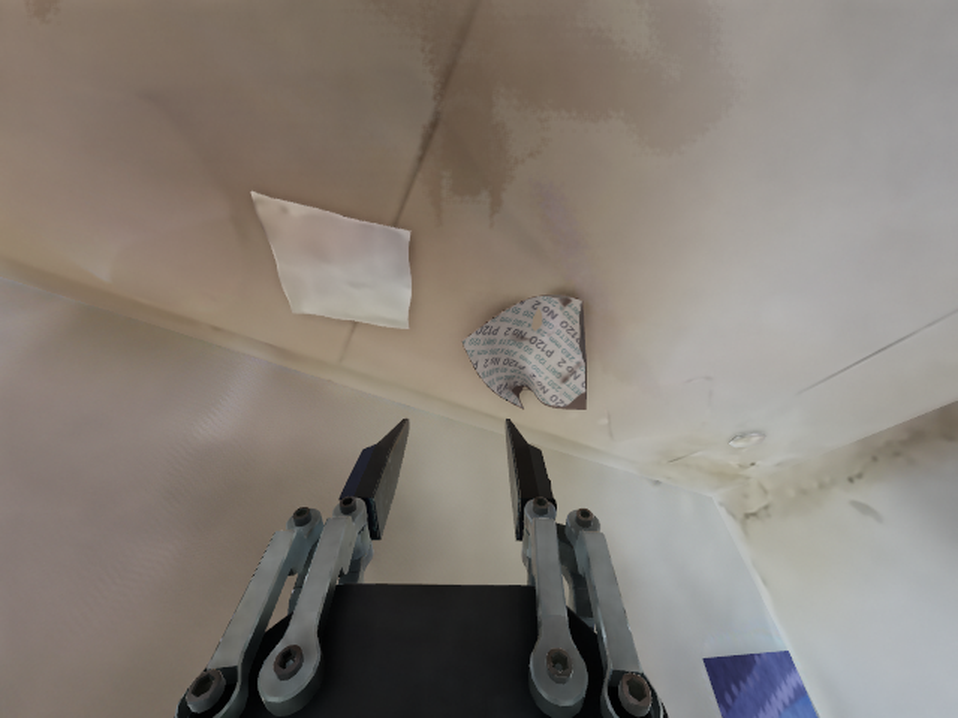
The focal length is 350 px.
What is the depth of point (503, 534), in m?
0.311
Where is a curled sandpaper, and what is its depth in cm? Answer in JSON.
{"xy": [514, 355], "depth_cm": 29.2}
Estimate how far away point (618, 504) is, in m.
0.408
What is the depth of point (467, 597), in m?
0.085
